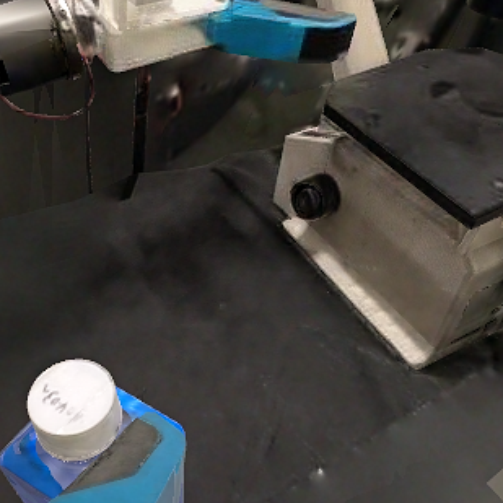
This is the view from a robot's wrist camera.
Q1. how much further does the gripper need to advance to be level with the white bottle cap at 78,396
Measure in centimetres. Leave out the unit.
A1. 3.2

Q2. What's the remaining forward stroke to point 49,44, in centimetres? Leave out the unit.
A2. 16.2

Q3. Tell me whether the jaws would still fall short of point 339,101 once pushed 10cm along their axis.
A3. Yes.

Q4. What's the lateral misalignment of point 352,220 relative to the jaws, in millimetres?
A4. right by 188

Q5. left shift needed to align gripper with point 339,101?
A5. No.

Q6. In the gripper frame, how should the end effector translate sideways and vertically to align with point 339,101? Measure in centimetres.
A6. right by 15.8, then up by 16.0

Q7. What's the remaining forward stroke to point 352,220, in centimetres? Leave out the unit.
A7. 33.1

